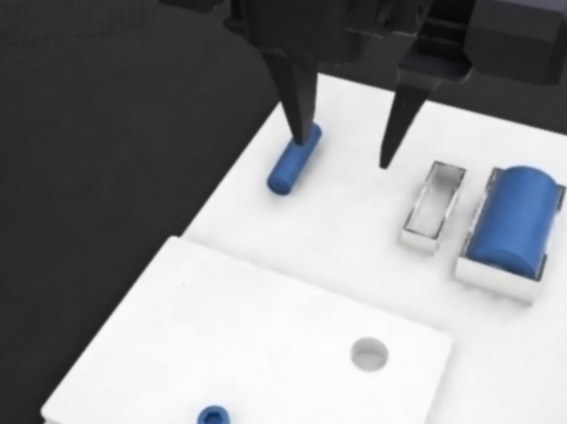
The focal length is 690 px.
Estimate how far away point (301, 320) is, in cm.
31.7
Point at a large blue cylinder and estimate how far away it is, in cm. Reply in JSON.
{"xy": [519, 215], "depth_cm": 32.9}
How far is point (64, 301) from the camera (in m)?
0.35
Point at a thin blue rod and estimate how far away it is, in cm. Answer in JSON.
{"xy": [293, 167], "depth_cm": 38.5}
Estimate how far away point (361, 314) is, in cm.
31.8
